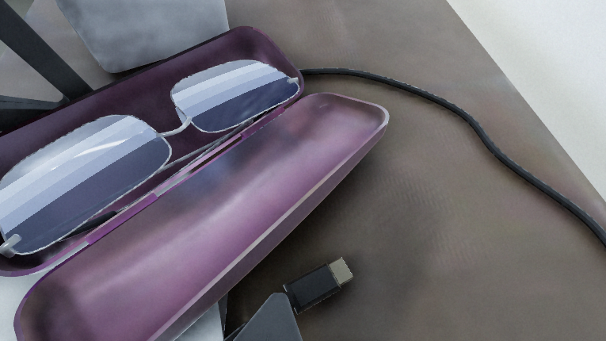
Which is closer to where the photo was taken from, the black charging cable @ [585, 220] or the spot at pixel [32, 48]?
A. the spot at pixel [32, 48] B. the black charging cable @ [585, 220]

A

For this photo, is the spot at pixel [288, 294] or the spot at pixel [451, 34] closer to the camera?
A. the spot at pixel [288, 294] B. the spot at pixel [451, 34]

A

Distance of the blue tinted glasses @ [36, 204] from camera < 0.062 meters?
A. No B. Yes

A

